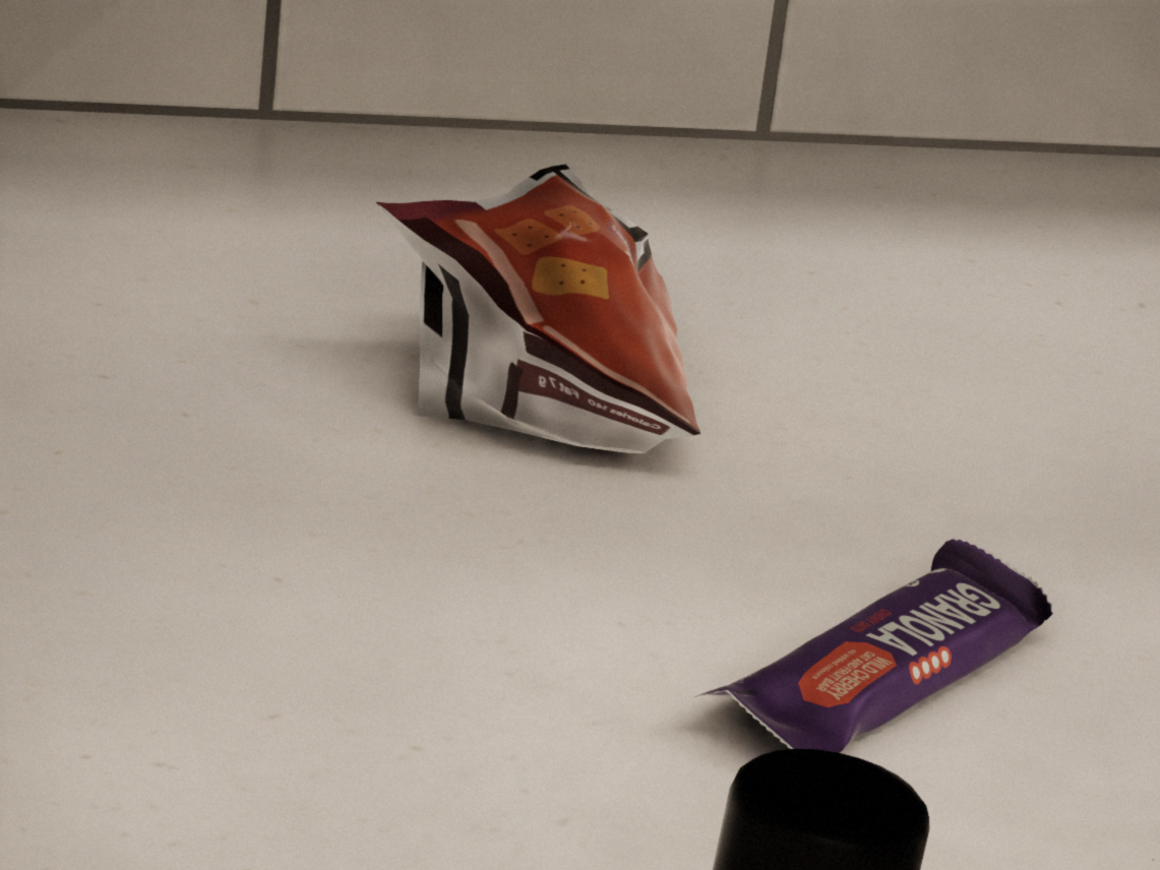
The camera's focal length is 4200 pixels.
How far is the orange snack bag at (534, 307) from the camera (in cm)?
148.1
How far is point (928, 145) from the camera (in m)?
1.72
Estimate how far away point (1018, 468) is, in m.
1.48
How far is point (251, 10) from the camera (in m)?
1.64
